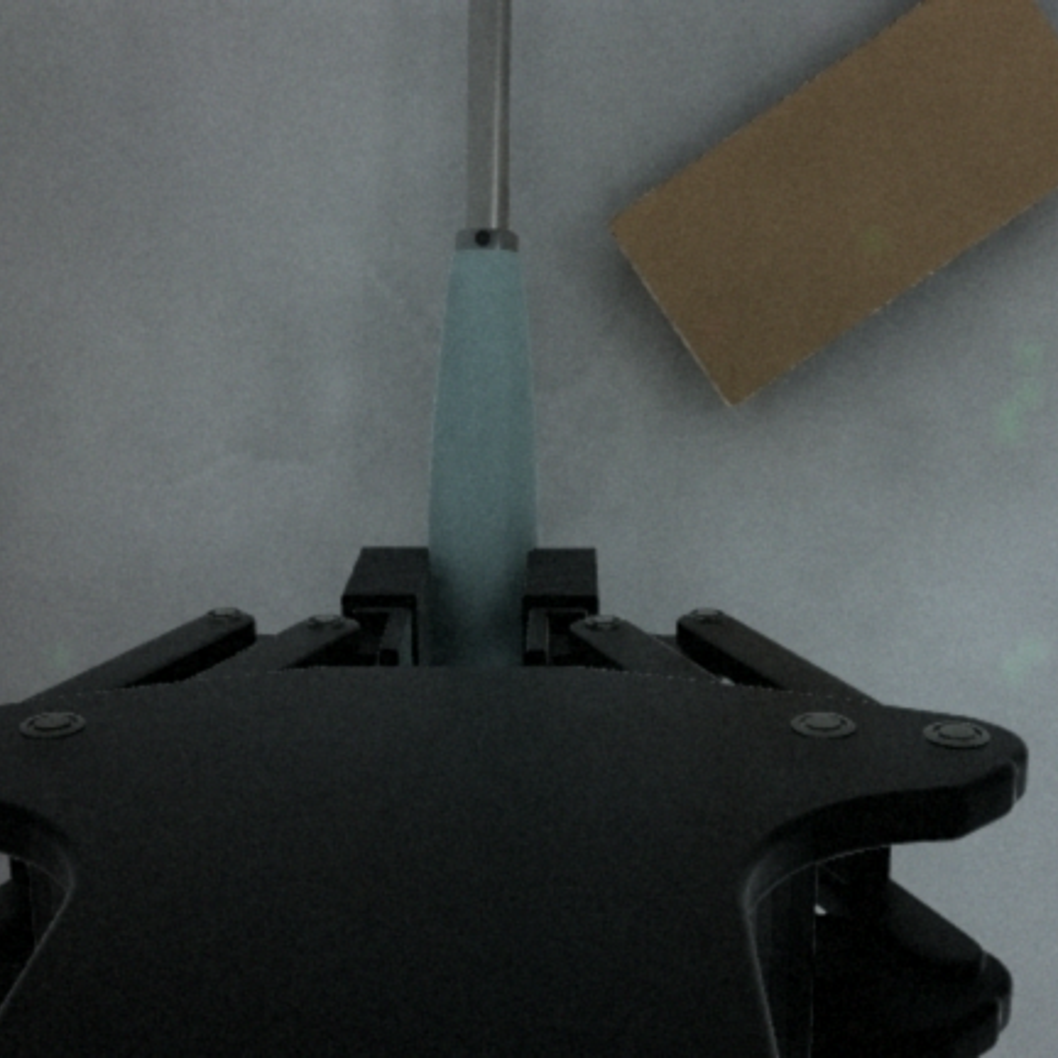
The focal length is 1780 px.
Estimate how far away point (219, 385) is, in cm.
26.0
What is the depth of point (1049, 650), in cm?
25.4
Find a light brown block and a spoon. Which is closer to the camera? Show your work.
Light brown block: pixel (875, 123), depth: about 22.4 cm
Spoon: pixel (491, 579), depth: about 19.8 cm
Depths: 19.8 < 22.4
Closer to the camera: spoon
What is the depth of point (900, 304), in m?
0.252
